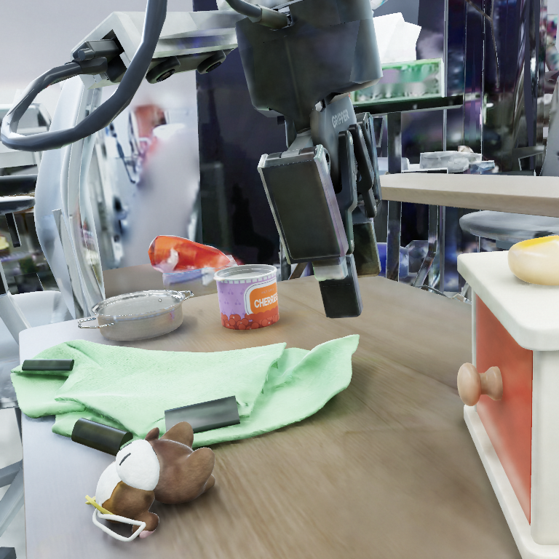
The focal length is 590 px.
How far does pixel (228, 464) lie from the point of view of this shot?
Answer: It's 14.0 inches away.
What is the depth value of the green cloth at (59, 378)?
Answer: Close to 19.8 inches.
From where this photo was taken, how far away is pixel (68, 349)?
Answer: Close to 20.6 inches.
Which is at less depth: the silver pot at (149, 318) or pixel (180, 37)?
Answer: Pixel (180, 37), by the look of it.
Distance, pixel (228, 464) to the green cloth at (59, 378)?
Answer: Around 8.5 inches, point to point.
